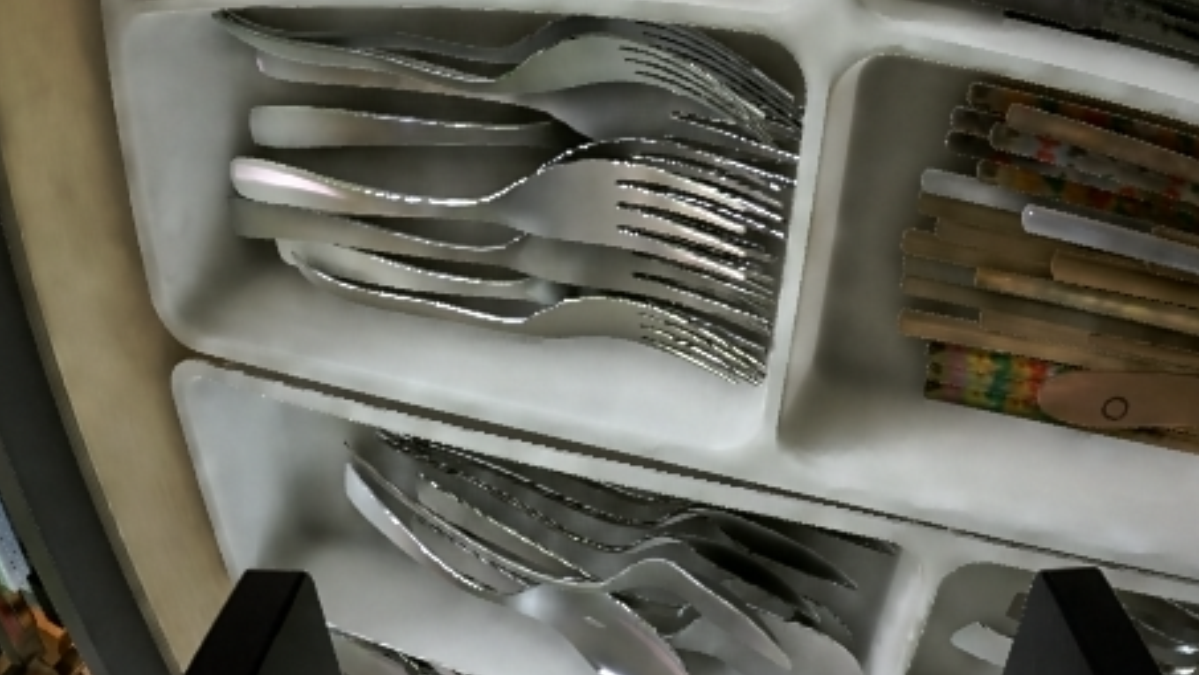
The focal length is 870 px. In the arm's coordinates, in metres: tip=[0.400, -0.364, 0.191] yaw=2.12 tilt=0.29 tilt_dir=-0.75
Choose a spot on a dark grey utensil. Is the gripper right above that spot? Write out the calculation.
Dark grey utensil: at (1094, 11)
Spot straight below the gripper: (815, 213)
Offset right in the image ≈ 0.063 m
Offset up in the image ≈ 0.054 m
Image right, in the arm's axes = (cos(yaw), sin(yaw)) = (cos(2.12), sin(2.12)) = (-0.522, 0.853)
Image up, in the arm's axes = (-sin(yaw), cos(yaw)) = (-0.853, -0.522)
Move = offset right × image right + offset up × image up = 0.063 × (-0.522, 0.853) + 0.054 × (-0.853, -0.522) = (-0.079, 0.026) m
Target = tip + move = (0.400, -0.364) + (-0.079, 0.026) = (0.321, -0.338) m
Length of the move = √((-0.079)² + 0.026²) = 0.083 m
Lined up (within 0.02 m)? 0.083 ≥ 0.02, so no
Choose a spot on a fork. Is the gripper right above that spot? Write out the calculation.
Fork: at (578, 260)
Spot straight below the gripper: (815, 213)
Offset right in the image ≈ -0.071 m
Offset up in the image ≈ -0.032 m
Image right, in the arm's axes = (cos(yaw), sin(yaw)) = (cos(2.12), sin(2.12)) = (-0.522, 0.853)
Image up, in the arm's axes = (-sin(yaw), cos(yaw)) = (-0.853, -0.522)
Move = offset right × image right + offset up × image up = -0.071 × (-0.522, 0.853) + (-0.032) × (-0.853, -0.522) = (0.064, -0.044) m
Target = tip + move = (0.400, -0.364) + (0.064, -0.044) = (0.464, -0.408) m
Length of the move = √(0.064² + (-0.044)²) = 0.078 m
Lined up (within 0.02 m)? 0.078 ≥ 0.02, so no
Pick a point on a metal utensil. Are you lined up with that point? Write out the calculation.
Metal utensil: at (520, 546)
Spot straight below the gripper: (815, 213)
Offset right in the image ≈ -0.103 m
Offset up in the image ≈ -0.155 m
Image right, in the arm's axes = (cos(yaw), sin(yaw)) = (cos(2.12), sin(2.12)) = (-0.522, 0.853)
Image up, in the arm's axes = (-sin(yaw), cos(yaw)) = (-0.853, -0.522)
Move = offset right × image right + offset up × image up = -0.103 × (-0.522, 0.853) + (-0.155) × (-0.853, -0.522) = (0.186, -0.007) m
Target = tip + move = (0.400, -0.364) + (0.186, -0.007) = (0.586, -0.371) m
Length of the move = √(0.186² + (-0.007)²) = 0.186 m
Lined up (within 0.02 m)? 0.186 ≥ 0.02, so no
